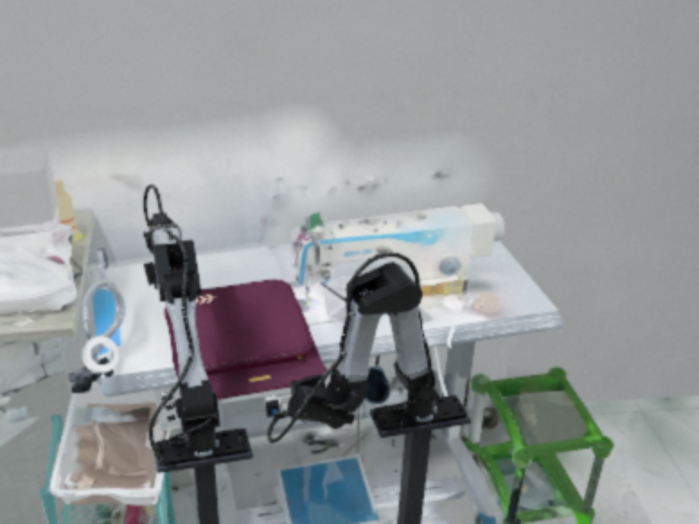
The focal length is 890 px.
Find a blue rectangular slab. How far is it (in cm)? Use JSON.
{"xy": [324, 503], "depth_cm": 273.8}
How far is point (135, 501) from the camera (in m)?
2.095
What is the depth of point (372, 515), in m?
2.716
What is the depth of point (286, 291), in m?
2.327
